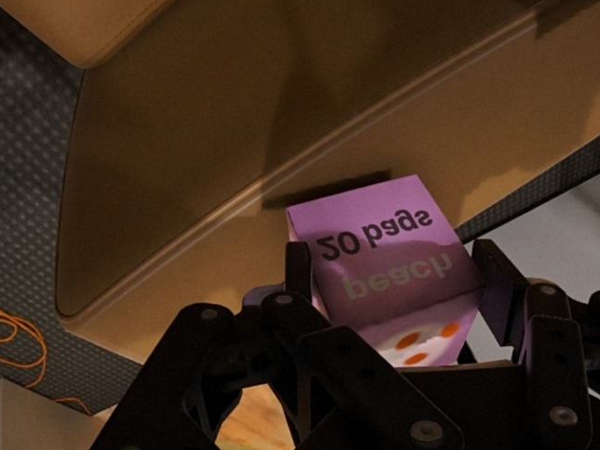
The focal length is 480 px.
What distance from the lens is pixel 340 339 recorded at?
9.4cm

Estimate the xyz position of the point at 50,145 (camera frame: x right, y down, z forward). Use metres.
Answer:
(-0.498, -0.164, 0.860)

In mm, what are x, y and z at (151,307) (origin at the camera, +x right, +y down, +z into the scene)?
(-70, 38, 214)

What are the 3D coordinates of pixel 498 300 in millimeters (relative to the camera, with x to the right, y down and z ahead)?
(61, 23, 137)

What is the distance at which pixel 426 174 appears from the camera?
20.5 cm

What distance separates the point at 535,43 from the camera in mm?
169

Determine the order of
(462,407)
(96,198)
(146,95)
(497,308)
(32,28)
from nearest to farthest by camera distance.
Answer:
(462,407)
(497,308)
(96,198)
(146,95)
(32,28)

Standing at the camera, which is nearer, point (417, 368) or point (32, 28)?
point (417, 368)

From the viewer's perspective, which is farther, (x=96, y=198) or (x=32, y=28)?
(x=32, y=28)

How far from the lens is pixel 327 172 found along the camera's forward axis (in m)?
0.189

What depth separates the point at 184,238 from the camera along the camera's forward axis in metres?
0.195

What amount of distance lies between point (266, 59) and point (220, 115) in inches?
1.49

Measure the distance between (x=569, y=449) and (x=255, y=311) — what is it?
0.084m

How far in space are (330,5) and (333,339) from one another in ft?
0.635

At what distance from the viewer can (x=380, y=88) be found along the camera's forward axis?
179 mm

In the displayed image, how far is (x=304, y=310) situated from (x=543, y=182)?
1.563 meters

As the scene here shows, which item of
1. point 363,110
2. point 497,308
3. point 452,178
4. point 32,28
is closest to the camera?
point 497,308

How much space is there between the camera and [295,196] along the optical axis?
0.193 m

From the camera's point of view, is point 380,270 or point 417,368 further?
point 380,270

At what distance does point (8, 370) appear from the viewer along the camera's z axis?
1.292 m

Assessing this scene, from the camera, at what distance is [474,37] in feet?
0.557

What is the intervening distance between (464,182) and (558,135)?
0.056 m

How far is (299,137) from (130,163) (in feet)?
0.361
